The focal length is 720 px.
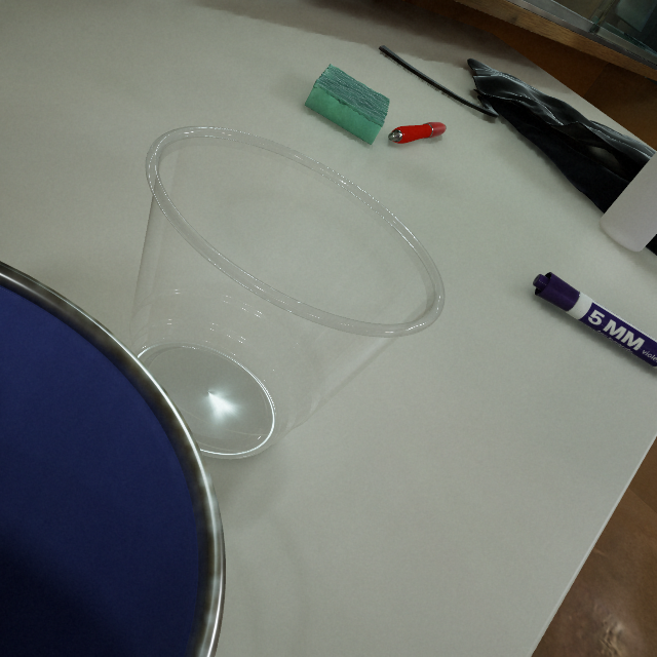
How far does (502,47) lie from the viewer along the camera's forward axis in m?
1.553

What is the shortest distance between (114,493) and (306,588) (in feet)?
0.361

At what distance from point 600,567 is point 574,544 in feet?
4.985

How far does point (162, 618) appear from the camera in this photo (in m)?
0.096

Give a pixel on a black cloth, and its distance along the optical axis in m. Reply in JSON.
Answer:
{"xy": [588, 183], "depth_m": 0.828}

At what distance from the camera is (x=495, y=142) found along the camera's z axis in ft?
2.621

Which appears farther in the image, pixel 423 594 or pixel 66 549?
pixel 423 594

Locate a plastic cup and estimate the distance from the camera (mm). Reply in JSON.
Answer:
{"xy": [245, 348], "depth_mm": 190}

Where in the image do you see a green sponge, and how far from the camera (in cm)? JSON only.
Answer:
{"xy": [369, 106], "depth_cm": 57.1}

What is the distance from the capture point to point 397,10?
3.893 feet

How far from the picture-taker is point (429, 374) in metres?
0.340

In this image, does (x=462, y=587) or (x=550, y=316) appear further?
(x=550, y=316)

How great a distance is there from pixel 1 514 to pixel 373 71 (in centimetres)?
70.6

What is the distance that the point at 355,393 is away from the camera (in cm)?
29.8

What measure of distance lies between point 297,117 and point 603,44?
123.3 cm

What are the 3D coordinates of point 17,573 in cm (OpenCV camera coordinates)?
(-5.9, 4.7, 13.7)

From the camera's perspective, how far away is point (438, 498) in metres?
0.273

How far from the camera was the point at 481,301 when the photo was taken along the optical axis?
0.438 m

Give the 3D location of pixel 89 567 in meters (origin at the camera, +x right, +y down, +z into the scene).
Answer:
(-0.040, 0.040, 0.122)

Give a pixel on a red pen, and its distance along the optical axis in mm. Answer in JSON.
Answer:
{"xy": [431, 130], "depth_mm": 651}

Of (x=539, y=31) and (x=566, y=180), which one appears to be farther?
(x=539, y=31)
